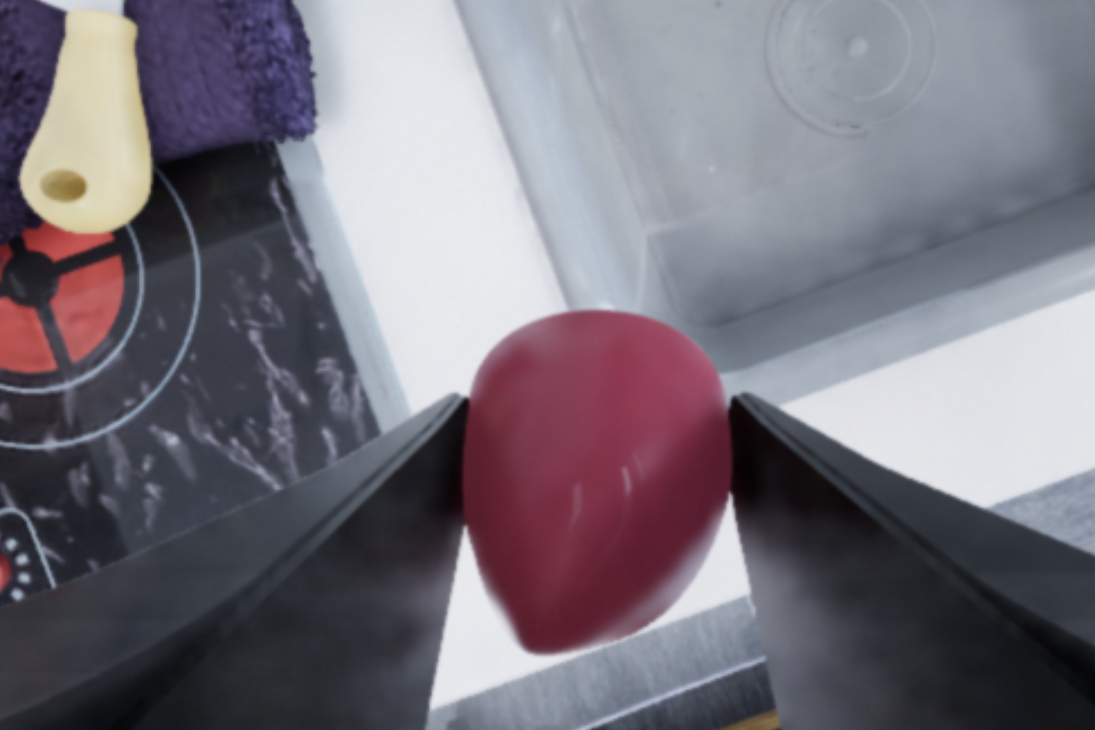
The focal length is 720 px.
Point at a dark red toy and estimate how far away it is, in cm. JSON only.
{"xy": [556, 495], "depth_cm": 8.2}
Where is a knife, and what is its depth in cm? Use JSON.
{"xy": [79, 131], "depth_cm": 16.8}
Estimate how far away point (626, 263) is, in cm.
22.3
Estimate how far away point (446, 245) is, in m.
0.200
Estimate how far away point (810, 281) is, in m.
0.264
